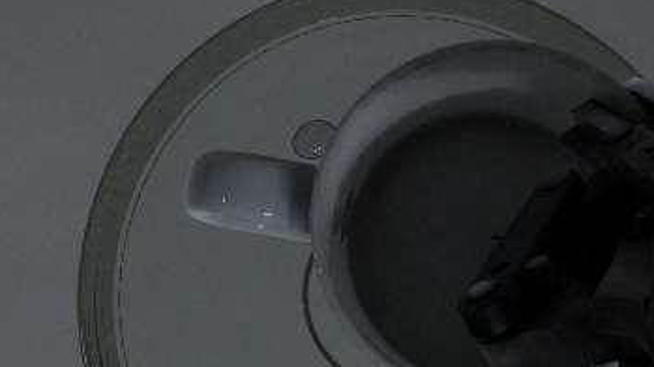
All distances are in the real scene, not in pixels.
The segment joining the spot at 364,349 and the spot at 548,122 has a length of 4.6 inches.
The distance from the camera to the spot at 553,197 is 12.9 inches.
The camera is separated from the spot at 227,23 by 26.0 inches.
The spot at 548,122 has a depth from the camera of 17.6 inches.
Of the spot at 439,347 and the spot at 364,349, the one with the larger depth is the spot at 439,347.
